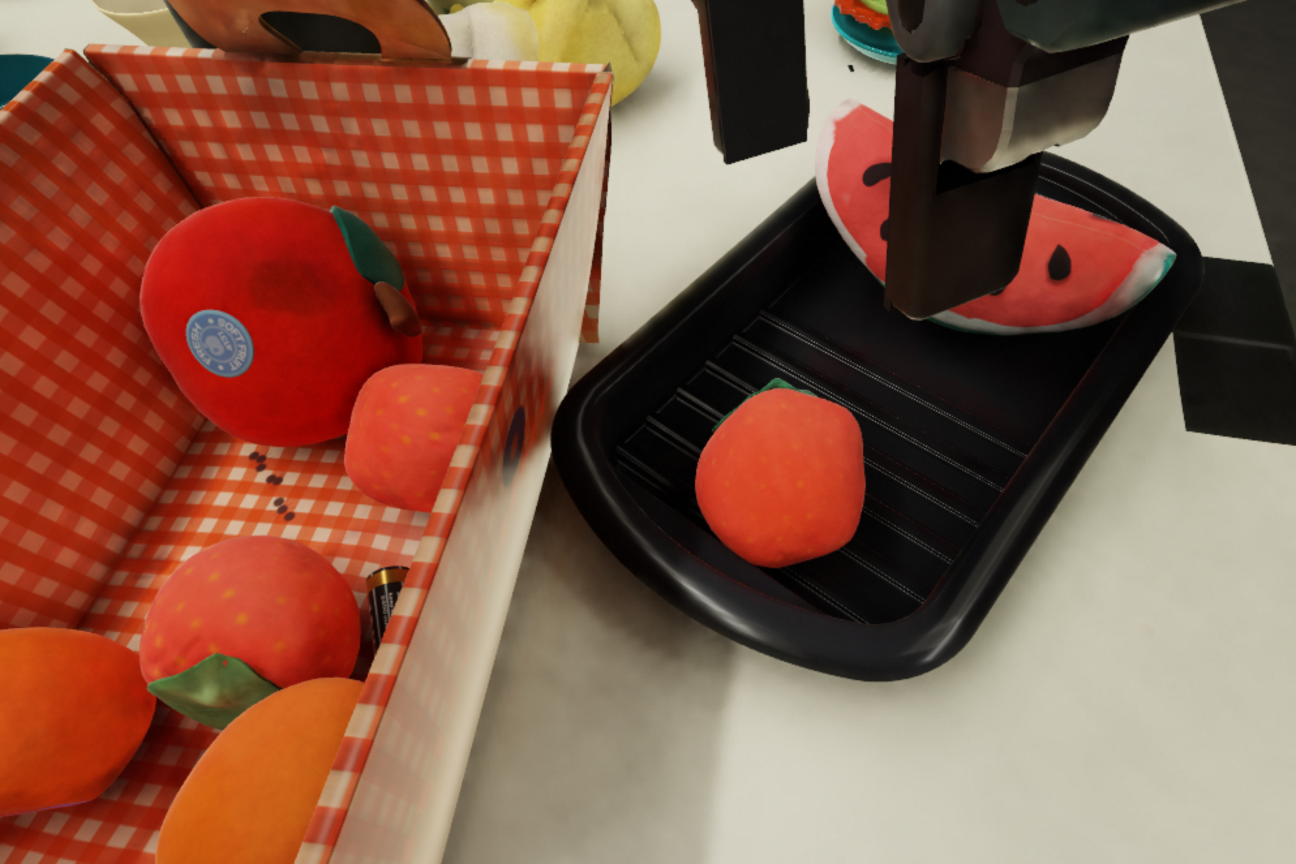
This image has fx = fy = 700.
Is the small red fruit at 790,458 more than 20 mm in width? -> yes
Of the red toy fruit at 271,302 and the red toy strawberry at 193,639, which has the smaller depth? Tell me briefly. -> Closer: the red toy strawberry
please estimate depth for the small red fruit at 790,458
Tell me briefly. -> The camera is 200 mm from the small red fruit at 790,458.
